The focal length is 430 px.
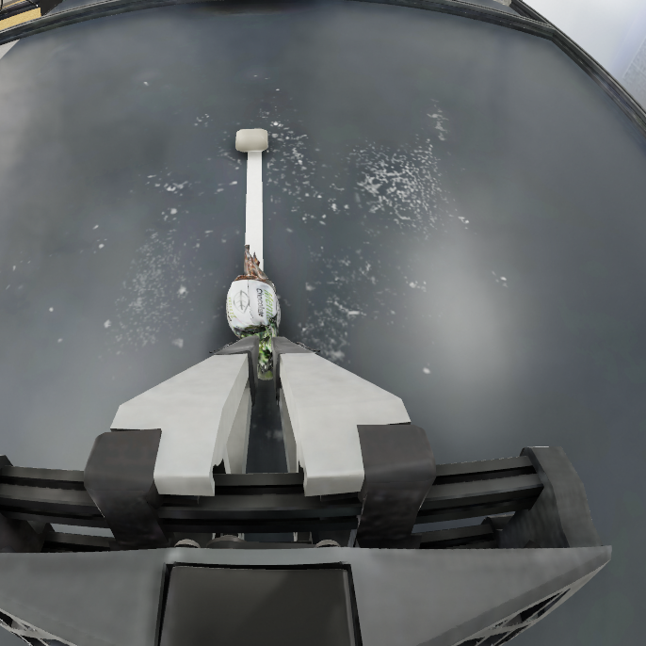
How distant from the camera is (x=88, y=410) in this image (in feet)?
0.525

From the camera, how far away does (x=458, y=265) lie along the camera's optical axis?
8.62 inches

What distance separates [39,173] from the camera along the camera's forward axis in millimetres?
237

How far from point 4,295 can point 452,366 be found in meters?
0.230

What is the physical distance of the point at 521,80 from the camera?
0.369 metres

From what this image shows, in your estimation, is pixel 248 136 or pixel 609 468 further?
pixel 248 136

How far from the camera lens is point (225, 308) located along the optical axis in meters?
0.192

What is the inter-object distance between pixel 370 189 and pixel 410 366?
4.41 inches

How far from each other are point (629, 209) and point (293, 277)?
277 millimetres

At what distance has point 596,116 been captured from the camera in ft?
1.179

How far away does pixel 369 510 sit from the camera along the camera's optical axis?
8.1 cm

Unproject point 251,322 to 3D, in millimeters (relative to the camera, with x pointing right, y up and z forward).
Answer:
(-27, 0, 166)

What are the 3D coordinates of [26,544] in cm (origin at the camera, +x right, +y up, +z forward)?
(-7.6, -5.6, 8.2)

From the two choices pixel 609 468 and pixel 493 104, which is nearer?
pixel 609 468

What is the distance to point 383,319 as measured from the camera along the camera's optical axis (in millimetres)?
196

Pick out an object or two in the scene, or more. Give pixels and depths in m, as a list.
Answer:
- candy (253, 295): 0.170 m

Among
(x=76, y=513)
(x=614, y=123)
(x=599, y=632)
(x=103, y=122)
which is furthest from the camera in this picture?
(x=614, y=123)

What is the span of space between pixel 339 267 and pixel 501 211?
0.117 metres
